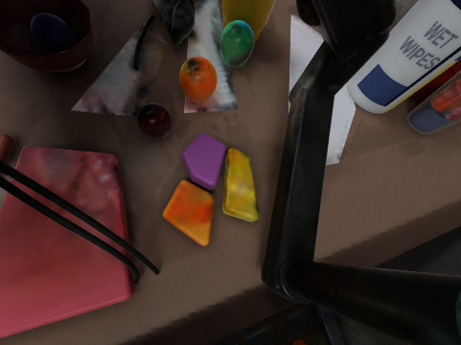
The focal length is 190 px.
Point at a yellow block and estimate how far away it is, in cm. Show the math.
Location: (238, 172)
Endpoints: (241, 151), (241, 218)
Apparent size = 218 - 151 = 67 px
Physical size: about 9.3 cm
Distance from the camera = focal length * physical size / apparent size = 190 * 9.3 / 67 = 26.4 cm
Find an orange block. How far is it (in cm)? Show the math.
Location: (195, 222)
Endpoints: (170, 199), (211, 222)
Apparent size = sqrt((211 - 170)^2 + (222 - 199)^2) = 47 px
Physical size: about 5.8 cm
Distance from the camera = focal length * physical size / apparent size = 190 * 5.8 / 47 = 23.4 cm
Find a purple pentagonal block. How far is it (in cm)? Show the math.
Location: (203, 164)
Endpoints: (184, 149), (221, 168)
Apparent size = sqrt((221 - 184)^2 + (168 - 149)^2) = 42 px
Physical size: about 5.6 cm
Distance from the camera = focal length * physical size / apparent size = 190 * 5.6 / 42 = 25.3 cm
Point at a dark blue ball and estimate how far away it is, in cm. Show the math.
Location: (43, 30)
Endpoints: (35, 40), (66, 25)
Apparent size = sqrt((66 - 35)^2 + (40 - 25)^2) = 34 px
Physical size: about 4.5 cm
Distance from the camera = focal length * physical size / apparent size = 190 * 4.5 / 34 = 25.1 cm
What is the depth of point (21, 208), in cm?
19.8
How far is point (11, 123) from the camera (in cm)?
24.5
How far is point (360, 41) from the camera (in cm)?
17.0
